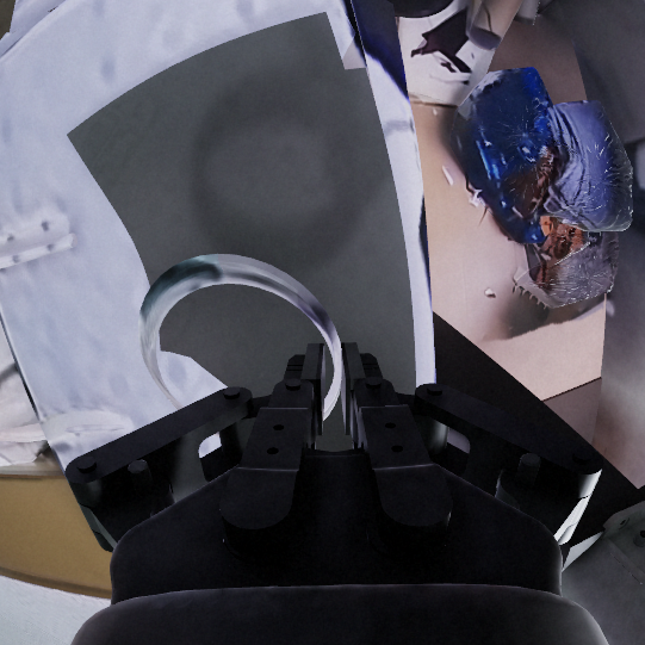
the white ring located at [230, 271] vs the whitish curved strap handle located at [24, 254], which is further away whitish curved strap handle
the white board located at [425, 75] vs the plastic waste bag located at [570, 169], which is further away white board
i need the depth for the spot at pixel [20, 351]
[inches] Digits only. 8.0
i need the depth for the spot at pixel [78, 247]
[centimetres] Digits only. 18.5
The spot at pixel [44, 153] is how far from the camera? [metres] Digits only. 0.167
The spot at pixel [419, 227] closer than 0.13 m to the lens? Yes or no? No.
